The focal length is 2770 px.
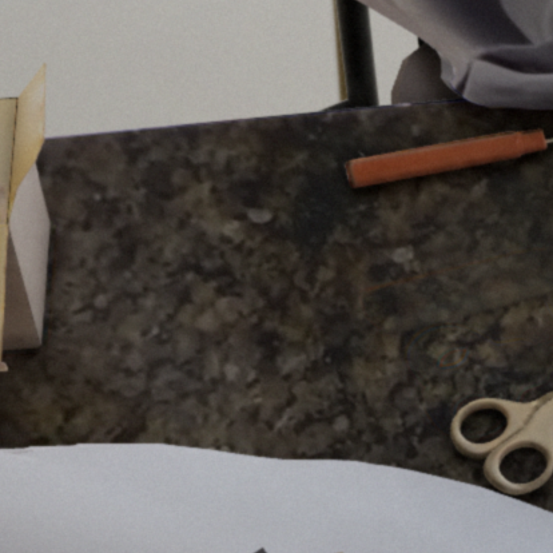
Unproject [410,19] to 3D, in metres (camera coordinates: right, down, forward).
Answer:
(0.074, -0.141, 1.515)

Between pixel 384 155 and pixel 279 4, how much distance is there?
1247 mm

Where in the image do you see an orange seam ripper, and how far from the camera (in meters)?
(373,164), 1.417 meters

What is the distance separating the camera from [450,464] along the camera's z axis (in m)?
1.315

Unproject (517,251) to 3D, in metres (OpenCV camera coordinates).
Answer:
(0.120, -0.012, 1.385)

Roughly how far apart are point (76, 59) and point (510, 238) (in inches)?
50.97

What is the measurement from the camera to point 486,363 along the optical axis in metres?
1.347

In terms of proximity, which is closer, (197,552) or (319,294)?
(197,552)

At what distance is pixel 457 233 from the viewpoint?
4.578ft

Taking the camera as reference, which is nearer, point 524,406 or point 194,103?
point 524,406

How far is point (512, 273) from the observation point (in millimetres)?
1377

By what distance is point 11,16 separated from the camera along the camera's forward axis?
267.5cm

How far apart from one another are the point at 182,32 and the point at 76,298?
1.270 m

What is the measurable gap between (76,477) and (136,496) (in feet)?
0.099

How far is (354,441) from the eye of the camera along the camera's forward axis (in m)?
1.328

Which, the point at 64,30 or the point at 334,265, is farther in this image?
the point at 64,30

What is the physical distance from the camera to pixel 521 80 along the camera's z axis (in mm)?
1421

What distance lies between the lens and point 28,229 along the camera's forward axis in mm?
1355
